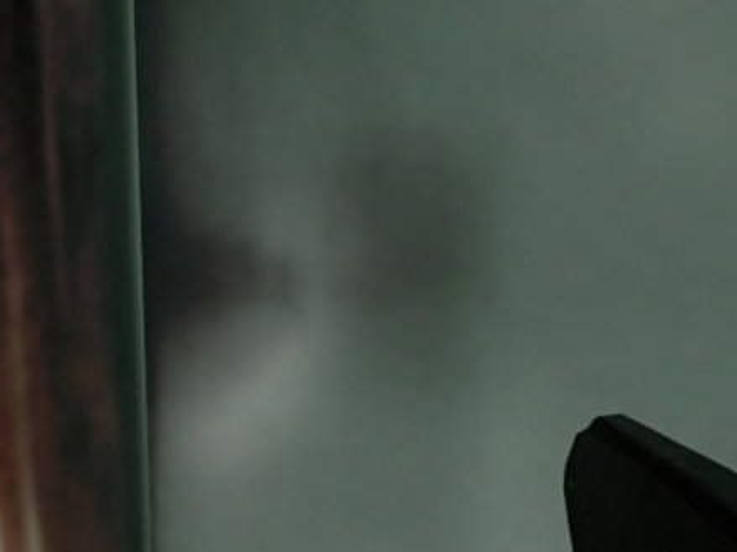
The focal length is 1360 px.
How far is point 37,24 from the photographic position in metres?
0.126

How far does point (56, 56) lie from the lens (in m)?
0.130

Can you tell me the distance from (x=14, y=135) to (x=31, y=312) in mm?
22

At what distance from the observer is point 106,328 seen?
0.500 feet

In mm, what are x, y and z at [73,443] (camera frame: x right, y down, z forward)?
(-35, 20, 157)

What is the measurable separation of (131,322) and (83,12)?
0.043 metres

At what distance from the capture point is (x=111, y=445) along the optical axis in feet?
0.534

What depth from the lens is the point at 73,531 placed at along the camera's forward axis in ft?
0.542

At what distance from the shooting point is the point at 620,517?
0.443 feet

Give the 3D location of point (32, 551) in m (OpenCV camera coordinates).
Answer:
(-0.042, 0.034, 0.165)

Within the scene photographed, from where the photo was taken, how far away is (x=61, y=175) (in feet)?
0.449

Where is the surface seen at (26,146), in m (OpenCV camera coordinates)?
(-0.034, -0.013, 0.132)

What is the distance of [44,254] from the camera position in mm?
140

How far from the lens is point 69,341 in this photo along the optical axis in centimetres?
14.9
